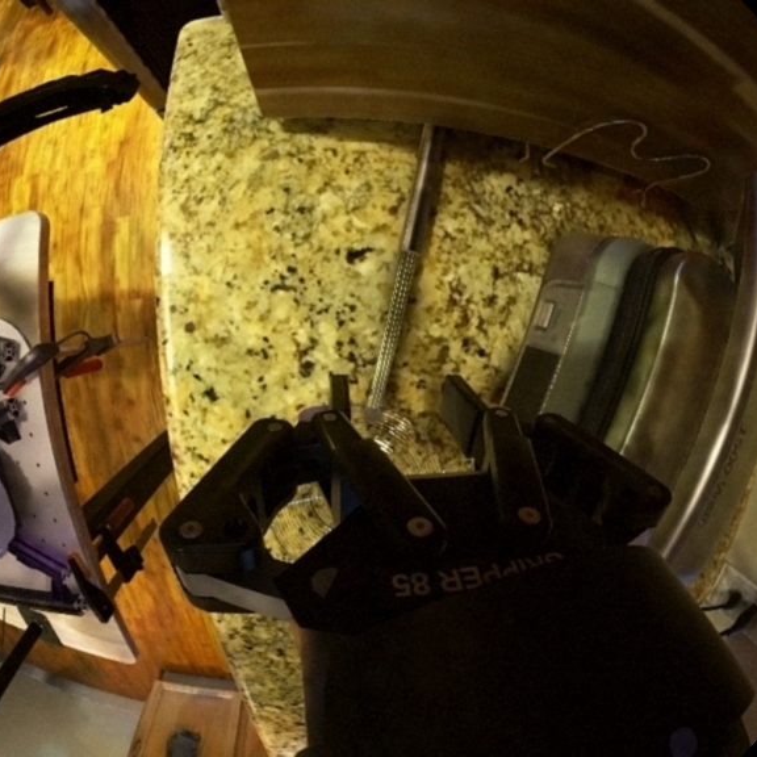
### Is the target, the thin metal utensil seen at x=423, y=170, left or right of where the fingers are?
right

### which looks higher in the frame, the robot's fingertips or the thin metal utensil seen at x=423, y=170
The thin metal utensil seen at x=423, y=170.

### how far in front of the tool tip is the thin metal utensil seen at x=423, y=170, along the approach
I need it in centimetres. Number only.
13.2

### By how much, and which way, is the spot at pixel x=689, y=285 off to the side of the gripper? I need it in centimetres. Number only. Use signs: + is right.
19.7

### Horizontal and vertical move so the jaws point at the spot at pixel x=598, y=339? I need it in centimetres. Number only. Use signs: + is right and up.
(15.4, 1.1)

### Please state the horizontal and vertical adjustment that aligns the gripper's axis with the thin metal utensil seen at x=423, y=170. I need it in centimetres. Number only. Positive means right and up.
(4.2, 11.9)

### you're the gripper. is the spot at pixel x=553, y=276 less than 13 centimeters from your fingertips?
No.

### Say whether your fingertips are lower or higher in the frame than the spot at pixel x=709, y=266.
Lower.

